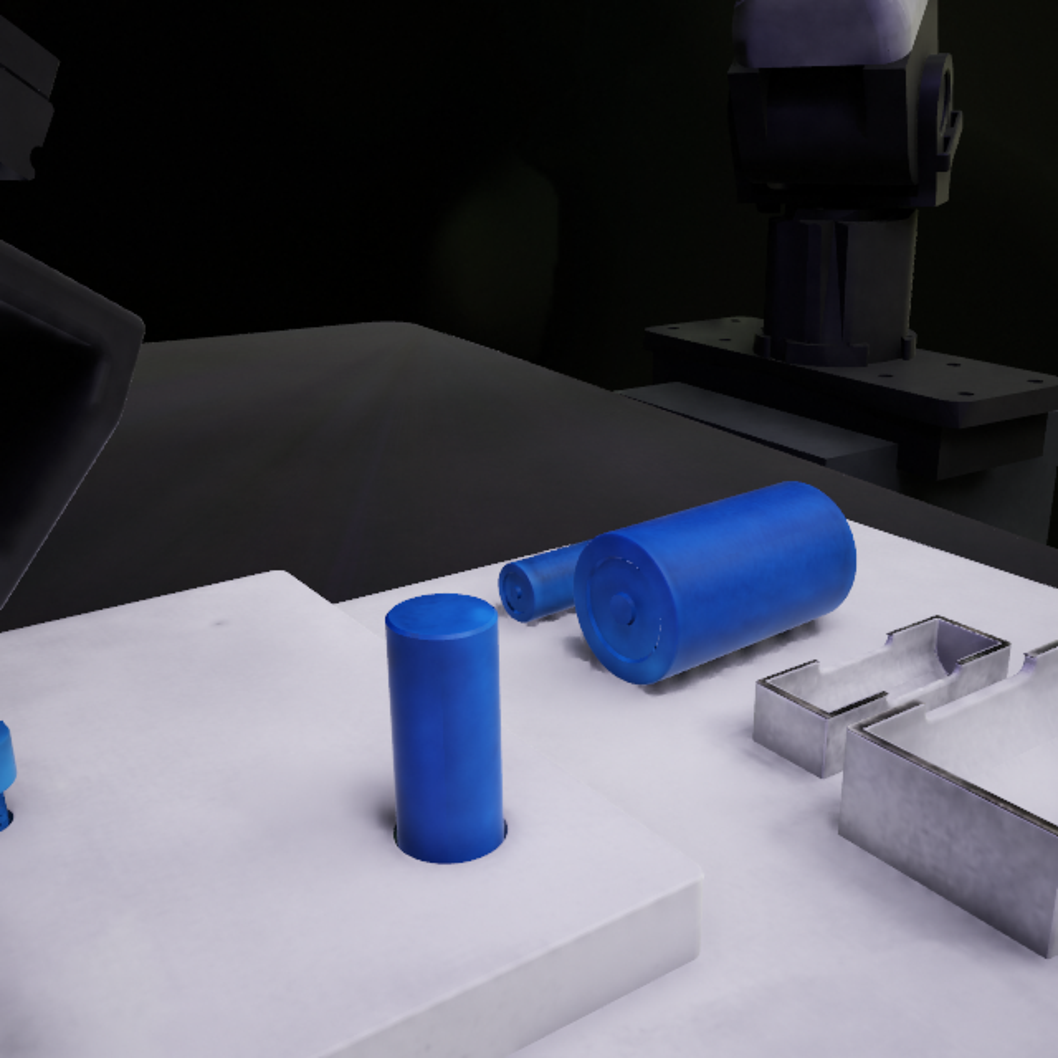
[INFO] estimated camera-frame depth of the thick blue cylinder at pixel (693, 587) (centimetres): 24
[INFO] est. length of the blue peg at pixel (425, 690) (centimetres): 4
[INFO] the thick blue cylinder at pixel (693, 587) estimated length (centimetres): 7
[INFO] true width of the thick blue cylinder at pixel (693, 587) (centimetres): 3
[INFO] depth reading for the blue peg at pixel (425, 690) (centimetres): 16
